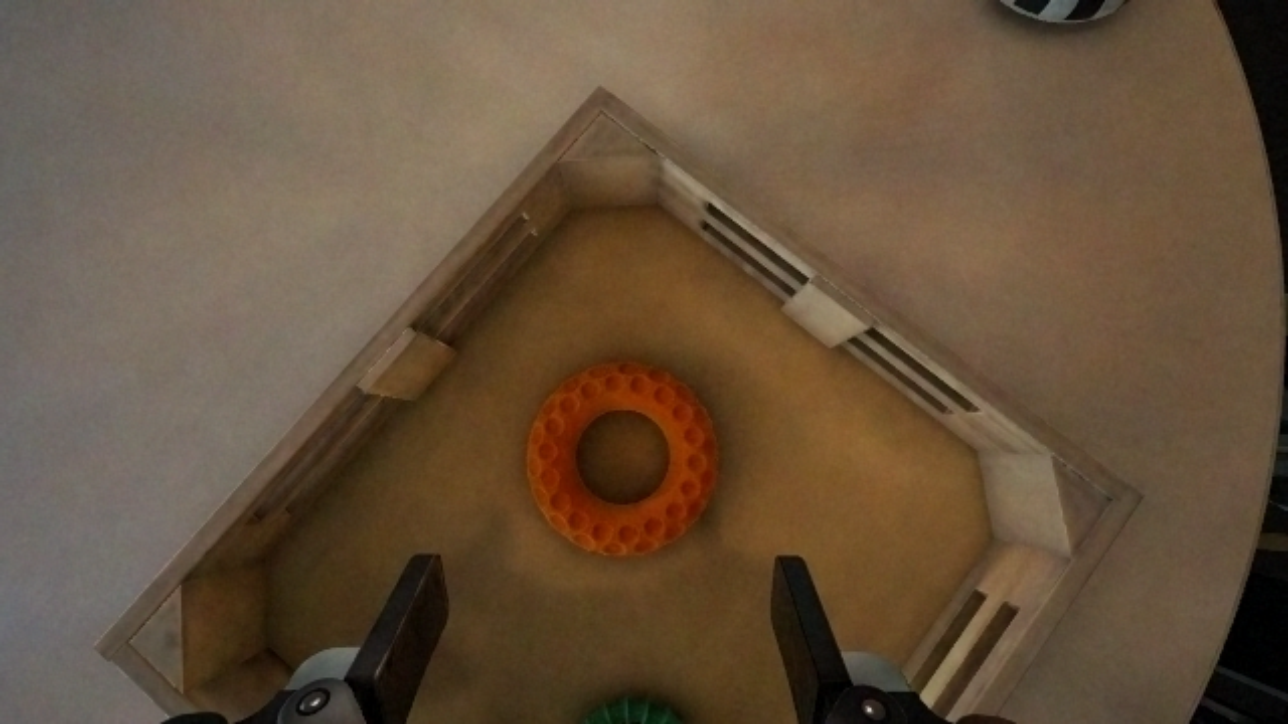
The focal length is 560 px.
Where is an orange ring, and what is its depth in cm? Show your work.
Pixel: (626, 525)
Edge pixels: (622, 362), (622, 557)
Span in pixels = 557 - 362 = 195 px
Actual span ≈ 8.8 cm
Depth = focal length × actual span / span in pixels = 560 × 8.8 / 195 = 25.3 cm
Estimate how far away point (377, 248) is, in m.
0.29
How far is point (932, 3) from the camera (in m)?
0.31
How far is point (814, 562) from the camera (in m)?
0.27
